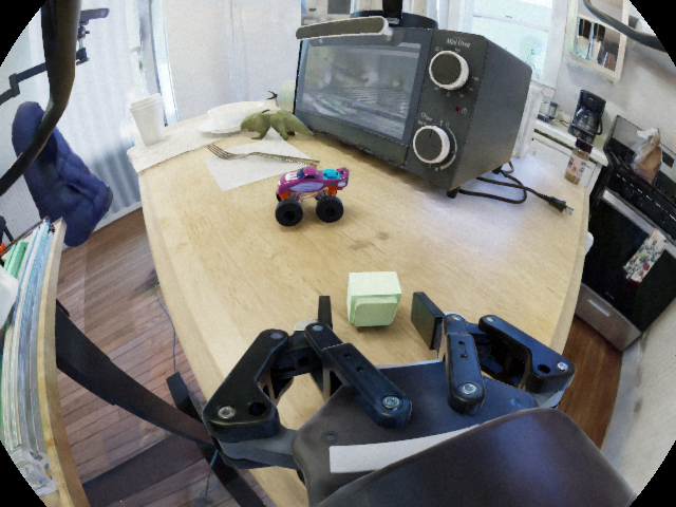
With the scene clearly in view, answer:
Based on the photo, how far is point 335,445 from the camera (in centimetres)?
5.8

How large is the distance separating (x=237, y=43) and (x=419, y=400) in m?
1.892

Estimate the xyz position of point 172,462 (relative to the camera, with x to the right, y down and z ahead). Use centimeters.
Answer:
(-56.4, 71.2, 58.3)

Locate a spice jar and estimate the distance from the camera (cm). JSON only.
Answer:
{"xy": [574, 168], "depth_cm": 40.4}

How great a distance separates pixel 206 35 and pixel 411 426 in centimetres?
185.4

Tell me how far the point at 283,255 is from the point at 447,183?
0.197 meters

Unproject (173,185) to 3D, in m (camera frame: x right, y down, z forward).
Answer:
(-0.246, -0.102, 0.337)

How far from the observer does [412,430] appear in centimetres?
6.2

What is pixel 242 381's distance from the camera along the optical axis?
7.9cm

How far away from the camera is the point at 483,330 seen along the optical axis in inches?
4.50

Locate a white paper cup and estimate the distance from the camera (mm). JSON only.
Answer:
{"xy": [147, 123], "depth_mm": 458}

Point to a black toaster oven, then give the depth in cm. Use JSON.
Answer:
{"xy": [410, 77], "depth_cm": 26.3}

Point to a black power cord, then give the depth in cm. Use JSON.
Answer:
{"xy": [559, 205], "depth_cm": 30.4}

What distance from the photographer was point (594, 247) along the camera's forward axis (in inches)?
37.74

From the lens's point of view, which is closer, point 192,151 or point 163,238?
point 163,238

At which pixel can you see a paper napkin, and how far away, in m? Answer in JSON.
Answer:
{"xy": [257, 167], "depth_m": 0.364}

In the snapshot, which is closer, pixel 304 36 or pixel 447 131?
pixel 447 131

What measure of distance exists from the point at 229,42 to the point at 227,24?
0.405ft

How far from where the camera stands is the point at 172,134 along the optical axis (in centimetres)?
55.1

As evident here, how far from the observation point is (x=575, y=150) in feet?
1.276

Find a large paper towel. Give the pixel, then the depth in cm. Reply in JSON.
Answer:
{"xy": [179, 144], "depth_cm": 48.1}

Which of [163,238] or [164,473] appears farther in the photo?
[164,473]

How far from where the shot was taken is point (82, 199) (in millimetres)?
459
